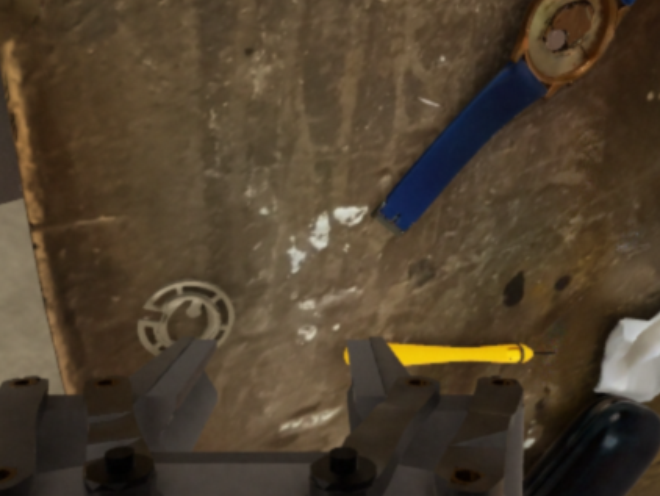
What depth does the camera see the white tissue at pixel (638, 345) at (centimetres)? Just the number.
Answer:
33.0
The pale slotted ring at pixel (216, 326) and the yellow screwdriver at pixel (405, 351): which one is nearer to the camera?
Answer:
pale slotted ring
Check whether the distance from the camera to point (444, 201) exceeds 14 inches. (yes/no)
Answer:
No.
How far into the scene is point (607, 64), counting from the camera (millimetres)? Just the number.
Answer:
232
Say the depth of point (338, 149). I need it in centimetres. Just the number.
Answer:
20.9
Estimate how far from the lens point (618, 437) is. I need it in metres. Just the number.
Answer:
0.318
